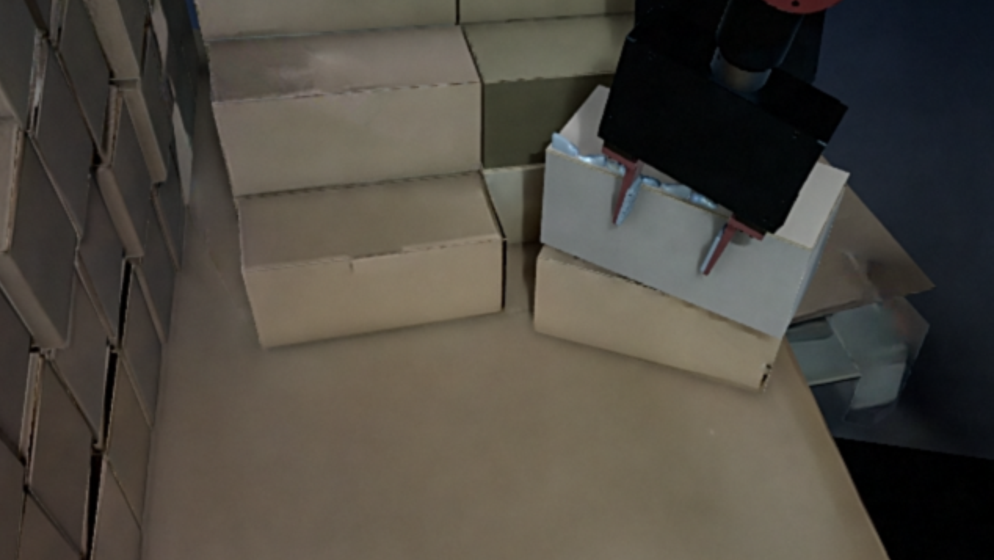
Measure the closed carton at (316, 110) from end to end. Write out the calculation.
Physical span ≈ 21.6 cm
Edge pixels: (214, 118), (481, 99)
Span in the image = √((481 − 214)² + (118 − 99)²) = 268 px
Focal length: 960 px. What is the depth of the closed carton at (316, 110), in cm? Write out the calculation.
Distance = focal length × physical span / span in the image = 960 × 21.6 / 268 = 77.4 cm
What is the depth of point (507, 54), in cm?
84.5
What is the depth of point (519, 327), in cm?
88.6
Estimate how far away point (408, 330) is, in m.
0.870
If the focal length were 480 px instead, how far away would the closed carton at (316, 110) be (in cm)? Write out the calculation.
Distance = focal length × physical span / span in the image = 480 × 21.6 / 268 = 38.7 cm
